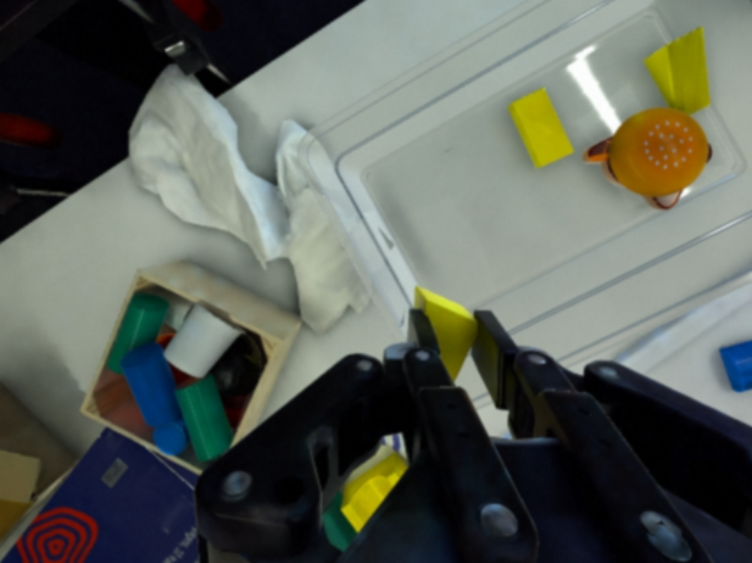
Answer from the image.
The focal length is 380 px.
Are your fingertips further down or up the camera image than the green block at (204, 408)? Up.
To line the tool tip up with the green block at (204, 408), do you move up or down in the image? Down.
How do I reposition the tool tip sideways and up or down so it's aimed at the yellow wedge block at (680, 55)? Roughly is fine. Right 21 cm and up 15 cm.
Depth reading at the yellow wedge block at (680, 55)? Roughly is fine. Roughly 29 cm.
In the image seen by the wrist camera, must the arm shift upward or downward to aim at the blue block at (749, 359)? Down.
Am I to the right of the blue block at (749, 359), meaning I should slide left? No.
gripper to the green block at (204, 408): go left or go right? Left.
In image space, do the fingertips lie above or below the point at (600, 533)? Above.
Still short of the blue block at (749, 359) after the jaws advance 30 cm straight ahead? No.
